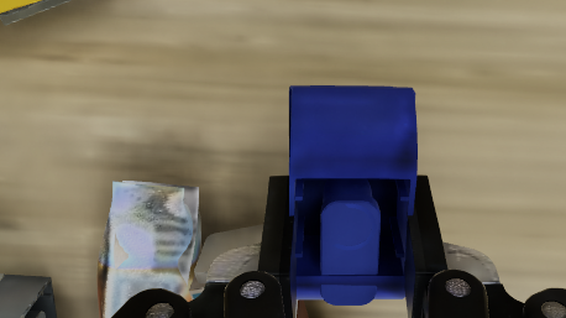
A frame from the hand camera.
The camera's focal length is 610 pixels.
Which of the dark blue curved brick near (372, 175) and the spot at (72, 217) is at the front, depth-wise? dark blue curved brick near (372, 175)
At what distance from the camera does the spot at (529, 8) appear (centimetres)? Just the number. 19.9
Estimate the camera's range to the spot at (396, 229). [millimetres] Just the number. 165
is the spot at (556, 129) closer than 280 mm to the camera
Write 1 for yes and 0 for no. 1
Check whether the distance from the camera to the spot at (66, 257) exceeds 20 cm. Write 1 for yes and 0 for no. 1
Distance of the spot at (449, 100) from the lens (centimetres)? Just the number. 21.5
